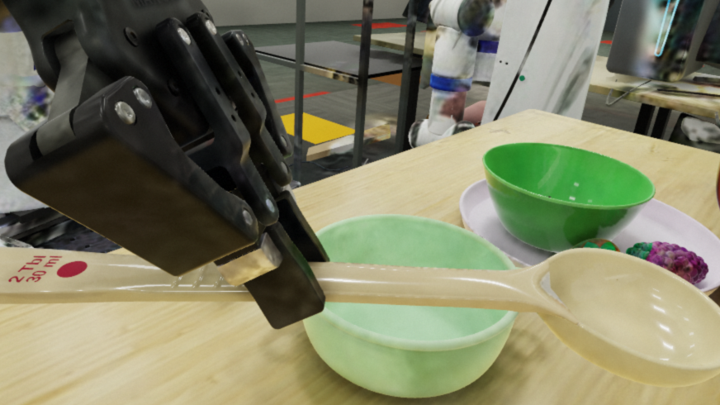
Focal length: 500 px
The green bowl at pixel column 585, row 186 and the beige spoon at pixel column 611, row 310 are 36.4 centimeters apart.
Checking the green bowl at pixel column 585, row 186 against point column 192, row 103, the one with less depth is point column 192, row 103.
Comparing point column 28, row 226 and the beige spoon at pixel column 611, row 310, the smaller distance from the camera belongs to the beige spoon at pixel column 611, row 310.
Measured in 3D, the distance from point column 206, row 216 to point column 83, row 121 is 3.7 centimeters.
